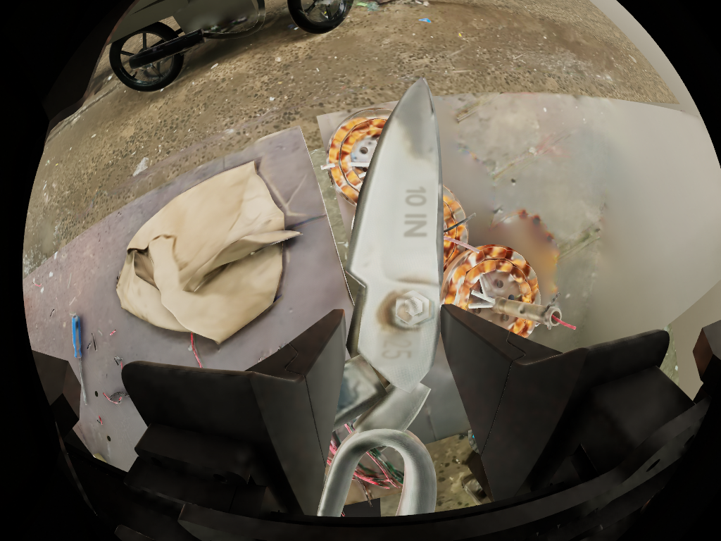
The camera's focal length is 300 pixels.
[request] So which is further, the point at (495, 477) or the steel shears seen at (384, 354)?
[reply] It's the steel shears seen at (384, 354).
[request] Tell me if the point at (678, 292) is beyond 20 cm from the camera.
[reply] Yes.
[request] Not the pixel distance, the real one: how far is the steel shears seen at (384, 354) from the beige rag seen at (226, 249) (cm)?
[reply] About 23.2 cm apart.
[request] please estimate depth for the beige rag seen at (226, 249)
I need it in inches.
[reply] It's roughly 11.0 in from the lens.
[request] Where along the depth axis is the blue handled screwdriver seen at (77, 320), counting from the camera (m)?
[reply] Estimated at 0.298 m.
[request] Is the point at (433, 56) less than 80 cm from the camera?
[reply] No.
